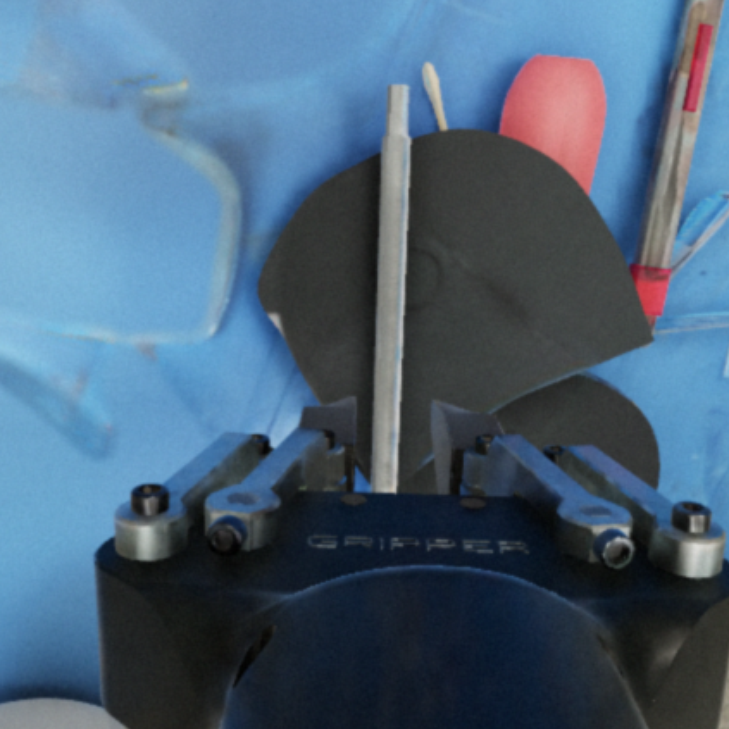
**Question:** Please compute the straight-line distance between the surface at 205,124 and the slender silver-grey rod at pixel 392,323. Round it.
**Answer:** Approximately 8 centimetres.

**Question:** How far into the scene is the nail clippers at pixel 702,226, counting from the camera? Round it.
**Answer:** Approximately 29 centimetres.

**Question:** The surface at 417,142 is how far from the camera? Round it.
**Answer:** Approximately 25 centimetres.

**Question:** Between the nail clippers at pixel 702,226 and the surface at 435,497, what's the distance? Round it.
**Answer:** Approximately 20 centimetres.

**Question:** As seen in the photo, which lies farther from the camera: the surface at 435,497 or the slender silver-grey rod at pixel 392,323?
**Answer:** The slender silver-grey rod at pixel 392,323.

